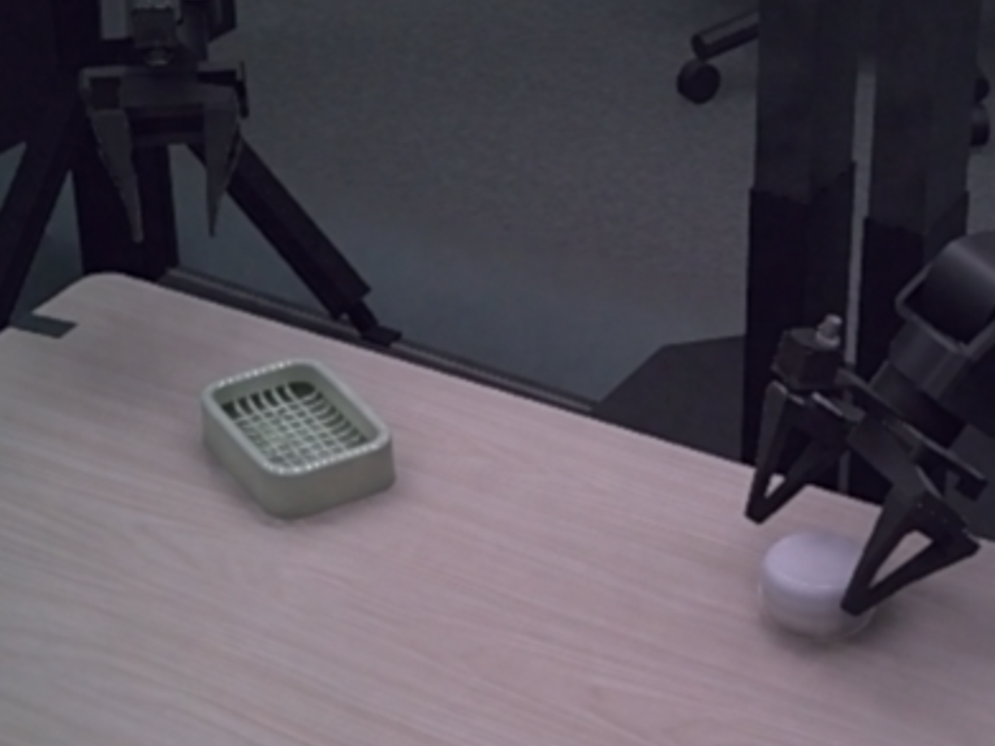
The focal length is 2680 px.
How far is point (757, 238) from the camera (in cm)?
201.3
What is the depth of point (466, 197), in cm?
326.2
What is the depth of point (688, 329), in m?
3.000
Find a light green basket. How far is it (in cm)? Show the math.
Location: (230, 449)
Edges: (218, 463), (374, 411)
Size in pixels = √((374 − 218)² + (463 − 411)²) = 164 px
Physical size ≈ 10.1 cm
Depth = focal length × physical size / size in pixels = 2680 × 10.1 / 164 = 165.0 cm
